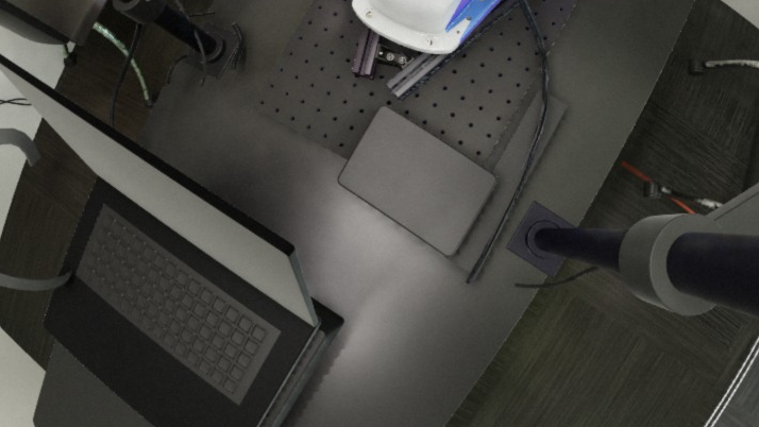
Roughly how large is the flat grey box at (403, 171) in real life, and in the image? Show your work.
True size ≈ 16.2 cm
Edge pixels: (358, 141), (475, 218)
Apparent size = √((475 - 358)² + (218 - 141)²) = 140 px
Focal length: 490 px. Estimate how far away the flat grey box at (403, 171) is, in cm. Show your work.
Depth = focal length · true size / apparent size = 490 · 16.2 / 140 = 56.7 cm
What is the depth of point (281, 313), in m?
0.54
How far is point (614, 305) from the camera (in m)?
1.22
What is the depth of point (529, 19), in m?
0.49
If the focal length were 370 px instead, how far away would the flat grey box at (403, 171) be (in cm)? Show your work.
Depth = focal length · true size / apparent size = 370 · 16.2 / 140 = 42.8 cm
